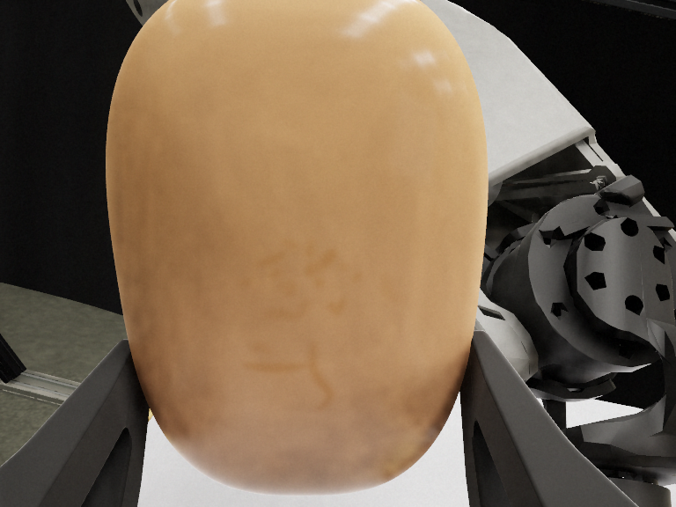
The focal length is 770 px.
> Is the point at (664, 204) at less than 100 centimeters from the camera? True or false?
false
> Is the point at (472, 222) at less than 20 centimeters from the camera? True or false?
true
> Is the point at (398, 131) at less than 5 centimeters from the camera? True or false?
false
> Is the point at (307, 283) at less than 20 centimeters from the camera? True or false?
true
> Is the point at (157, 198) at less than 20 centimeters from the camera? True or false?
true
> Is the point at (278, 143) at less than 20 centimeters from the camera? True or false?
true
